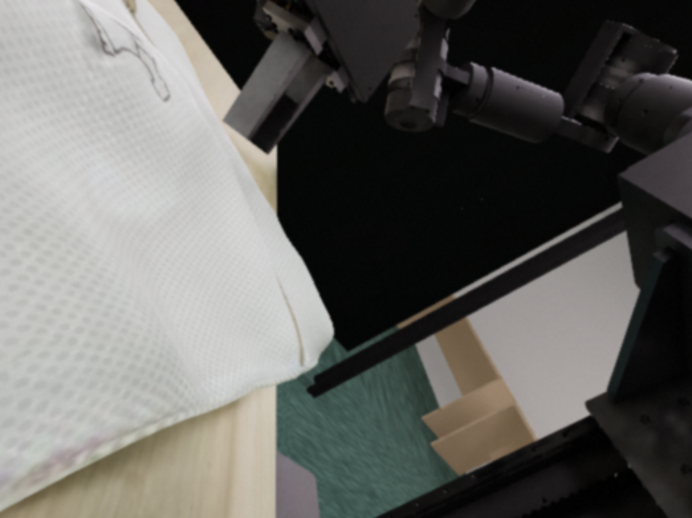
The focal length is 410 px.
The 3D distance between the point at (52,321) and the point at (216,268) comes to 13.0 centimetres.
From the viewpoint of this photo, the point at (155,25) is 38.7 centimetres away.
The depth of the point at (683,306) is 36.6 centimetres.
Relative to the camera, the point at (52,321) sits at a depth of 12.2 centimetres.
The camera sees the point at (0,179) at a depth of 13.1 centimetres.
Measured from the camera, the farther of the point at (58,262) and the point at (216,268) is the point at (216,268).
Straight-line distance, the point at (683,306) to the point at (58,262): 46.4 centimetres.
